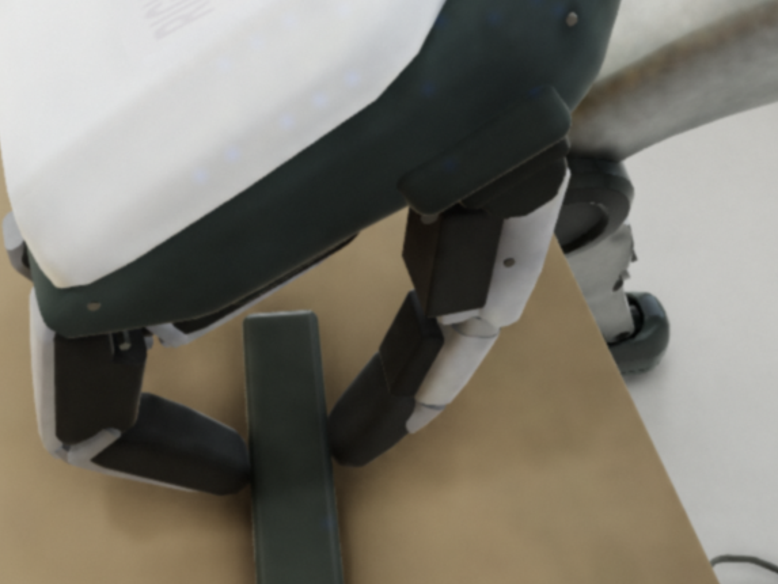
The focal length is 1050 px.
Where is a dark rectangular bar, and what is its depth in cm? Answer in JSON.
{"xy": [302, 569], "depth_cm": 23.9}
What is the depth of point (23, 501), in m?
0.25
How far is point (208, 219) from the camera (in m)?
0.17
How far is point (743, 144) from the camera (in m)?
1.04
